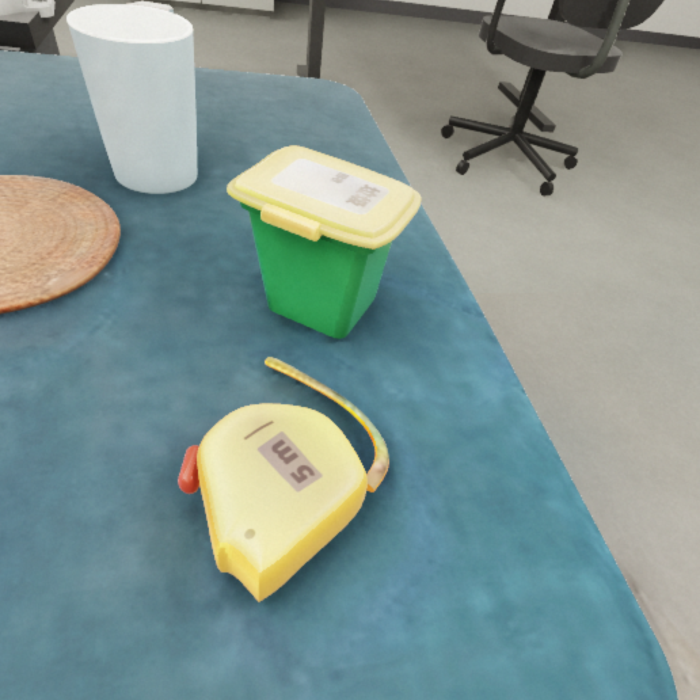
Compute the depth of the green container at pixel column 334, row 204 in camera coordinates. ~25.3cm
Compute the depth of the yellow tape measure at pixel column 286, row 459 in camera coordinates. ~20.6cm
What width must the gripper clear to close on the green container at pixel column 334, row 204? ~10.0cm
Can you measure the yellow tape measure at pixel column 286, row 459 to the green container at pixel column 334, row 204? ~13.6cm
